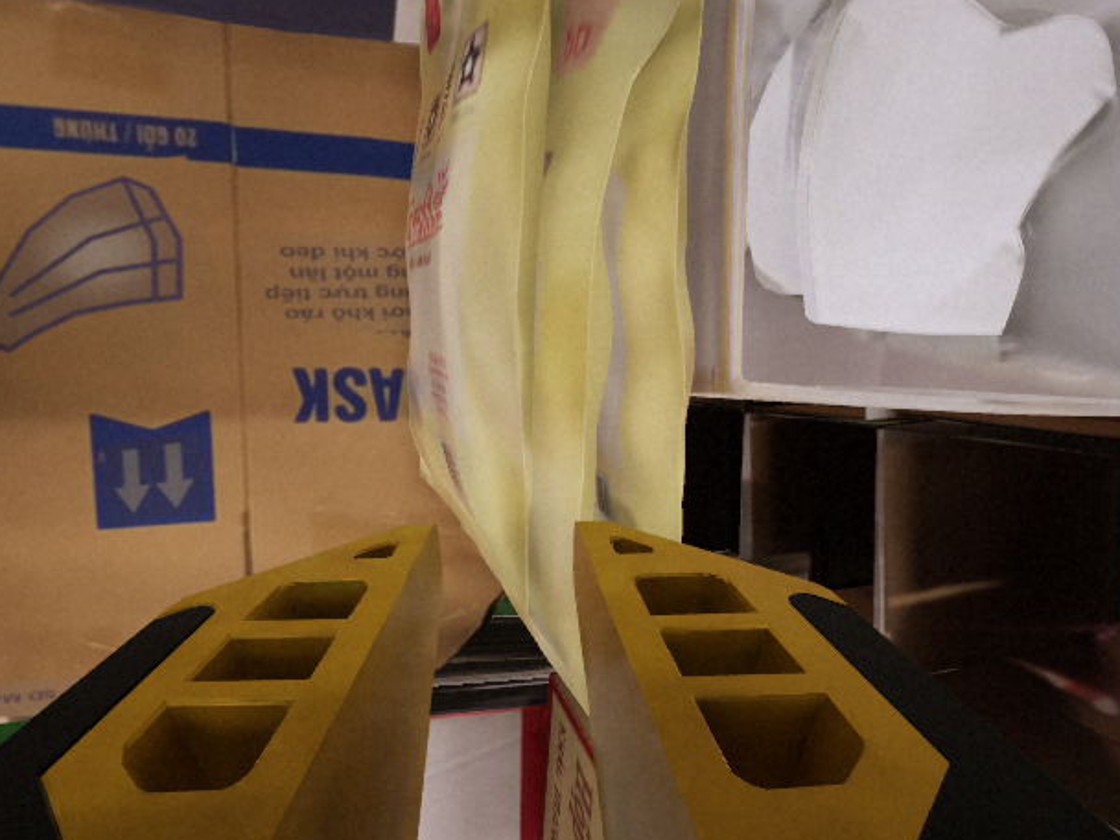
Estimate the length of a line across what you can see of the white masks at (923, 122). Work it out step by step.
True size ≈ 12.3 cm
Edge pixels: (830, 323), (979, 5)
Size in the image = √((979 - 830)² + (323 - 5)²) = 351 px
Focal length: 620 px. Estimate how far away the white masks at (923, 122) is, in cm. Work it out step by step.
Depth = focal length × true size / size in the image = 620 × 12.3 / 351 = 21.7 cm
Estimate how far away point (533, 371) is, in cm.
17.4
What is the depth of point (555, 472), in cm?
17.3
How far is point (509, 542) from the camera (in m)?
0.17
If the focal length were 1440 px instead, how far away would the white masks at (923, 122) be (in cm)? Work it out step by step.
Depth = focal length × true size / size in the image = 1440 × 12.3 / 351 = 50.5 cm
